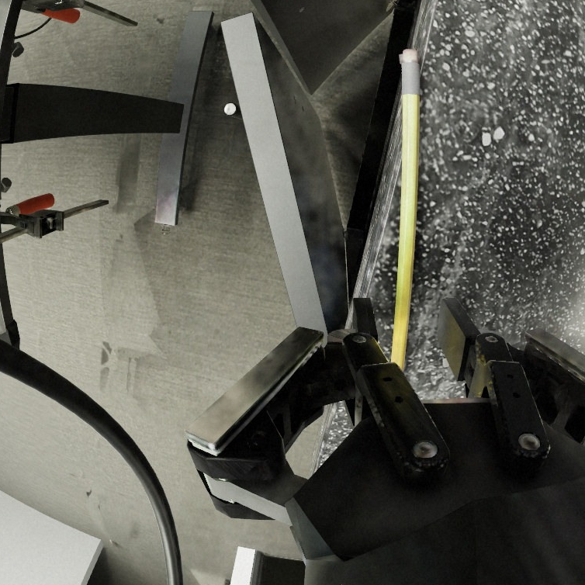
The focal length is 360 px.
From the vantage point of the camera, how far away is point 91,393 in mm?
1424

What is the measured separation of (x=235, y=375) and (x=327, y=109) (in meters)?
0.927

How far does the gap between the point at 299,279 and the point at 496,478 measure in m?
0.168

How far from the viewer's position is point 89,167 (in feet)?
3.389

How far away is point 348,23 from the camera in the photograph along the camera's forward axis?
1.674 ft

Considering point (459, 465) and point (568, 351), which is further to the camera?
point (568, 351)

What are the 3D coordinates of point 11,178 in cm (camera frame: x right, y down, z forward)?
(-110.0, -45.6, 107.2)

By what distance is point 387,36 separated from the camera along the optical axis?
0.796 metres

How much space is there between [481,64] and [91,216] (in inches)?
49.29

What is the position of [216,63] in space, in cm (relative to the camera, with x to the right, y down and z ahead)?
(-22.7, -65.3, 87.9)

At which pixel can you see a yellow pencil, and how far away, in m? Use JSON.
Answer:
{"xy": [410, 130], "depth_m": 0.138}

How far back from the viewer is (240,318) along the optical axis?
1181 millimetres

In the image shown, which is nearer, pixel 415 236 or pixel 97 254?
pixel 415 236

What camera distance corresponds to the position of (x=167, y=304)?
1.194 m

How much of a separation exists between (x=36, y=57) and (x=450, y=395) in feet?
5.044

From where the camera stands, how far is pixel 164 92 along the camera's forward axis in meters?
0.924

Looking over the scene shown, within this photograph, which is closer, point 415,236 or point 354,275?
point 415,236

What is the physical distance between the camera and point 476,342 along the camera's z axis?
0.116 metres
